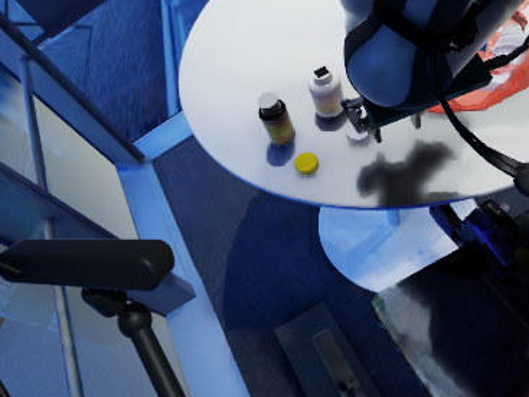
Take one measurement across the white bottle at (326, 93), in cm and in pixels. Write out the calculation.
Actual span ≈ 9.8 cm
Edge pixels: (321, 65), (331, 116)
Span in pixels = sqrt((331 - 321)^2 + (116 - 65)^2) = 52 px
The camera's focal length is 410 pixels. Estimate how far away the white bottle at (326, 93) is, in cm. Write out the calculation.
Depth = focal length * actual span / span in pixels = 410 * 9.8 / 52 = 77.3 cm
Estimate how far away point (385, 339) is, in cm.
147.0
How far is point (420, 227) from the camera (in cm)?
159.8
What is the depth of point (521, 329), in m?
0.50
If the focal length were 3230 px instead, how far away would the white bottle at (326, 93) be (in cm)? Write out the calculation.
Depth = focal length * actual span / span in pixels = 3230 * 9.8 / 52 = 608.7 cm
